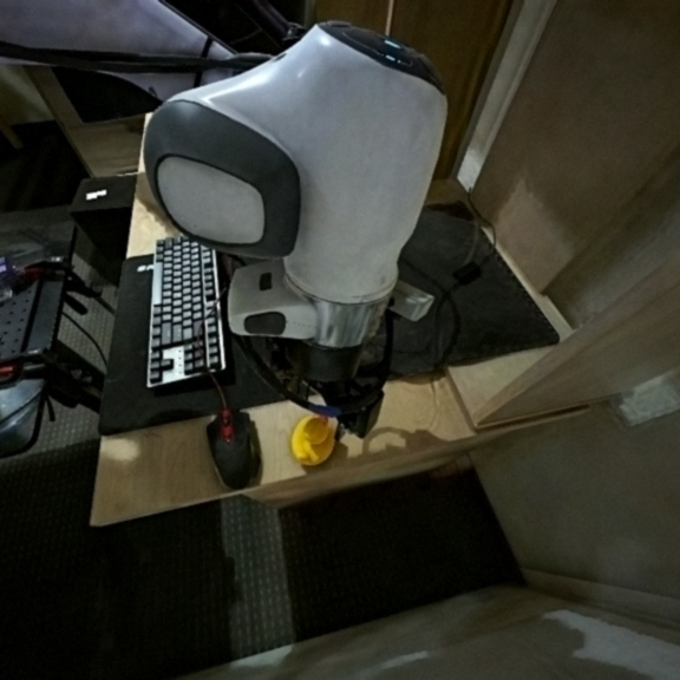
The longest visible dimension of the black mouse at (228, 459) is 4.7 in.
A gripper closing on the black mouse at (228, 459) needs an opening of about 2.5 in.
